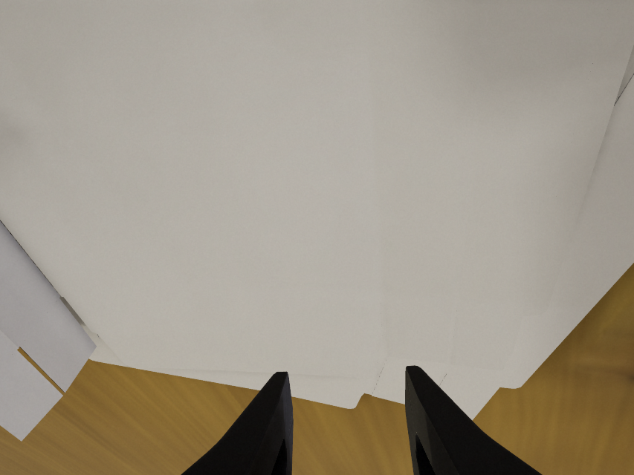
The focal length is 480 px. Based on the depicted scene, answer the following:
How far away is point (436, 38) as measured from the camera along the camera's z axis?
0.994ft

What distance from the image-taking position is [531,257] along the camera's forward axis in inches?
16.32

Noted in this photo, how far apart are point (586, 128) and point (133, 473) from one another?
4.017 feet

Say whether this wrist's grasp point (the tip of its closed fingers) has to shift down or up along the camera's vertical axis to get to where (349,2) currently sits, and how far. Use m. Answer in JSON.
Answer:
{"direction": "up", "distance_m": 0.183}

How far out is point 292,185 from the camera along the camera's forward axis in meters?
0.41

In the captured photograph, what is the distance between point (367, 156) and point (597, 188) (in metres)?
0.17

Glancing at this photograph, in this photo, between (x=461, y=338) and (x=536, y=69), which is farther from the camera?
(x=461, y=338)

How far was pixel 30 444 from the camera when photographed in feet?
3.66

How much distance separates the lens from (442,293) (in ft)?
1.55

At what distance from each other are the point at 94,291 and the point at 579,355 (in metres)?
0.57

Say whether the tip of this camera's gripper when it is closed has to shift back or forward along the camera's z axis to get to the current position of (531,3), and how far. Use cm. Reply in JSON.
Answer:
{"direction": "forward", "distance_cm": 16.4}

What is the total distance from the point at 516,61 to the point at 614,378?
45.2 centimetres

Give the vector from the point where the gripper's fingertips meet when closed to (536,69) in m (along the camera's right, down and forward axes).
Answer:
(0.132, -0.143, 0.189)

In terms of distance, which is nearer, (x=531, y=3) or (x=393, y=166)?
(x=531, y=3)

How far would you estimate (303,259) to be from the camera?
47.4 cm

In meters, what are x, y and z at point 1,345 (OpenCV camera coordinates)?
(-0.334, 0.114, 0.508)

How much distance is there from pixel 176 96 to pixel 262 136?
71 mm

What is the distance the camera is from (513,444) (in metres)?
0.73

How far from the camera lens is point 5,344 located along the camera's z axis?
0.51 meters

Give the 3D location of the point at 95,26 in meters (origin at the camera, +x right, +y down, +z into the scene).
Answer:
(-0.154, -0.147, 0.333)

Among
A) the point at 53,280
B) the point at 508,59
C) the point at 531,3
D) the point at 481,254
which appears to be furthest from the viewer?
the point at 53,280

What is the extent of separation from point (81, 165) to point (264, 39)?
8.39 inches

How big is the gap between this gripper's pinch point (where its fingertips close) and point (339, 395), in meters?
0.59

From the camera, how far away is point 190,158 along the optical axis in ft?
1.32

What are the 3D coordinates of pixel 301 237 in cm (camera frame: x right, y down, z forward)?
(-1.5, 0.0, 45.3)

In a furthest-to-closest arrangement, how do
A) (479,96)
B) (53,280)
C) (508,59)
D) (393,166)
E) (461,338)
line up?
1. (53,280)
2. (461,338)
3. (393,166)
4. (479,96)
5. (508,59)

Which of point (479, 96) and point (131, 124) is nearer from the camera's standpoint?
point (479, 96)
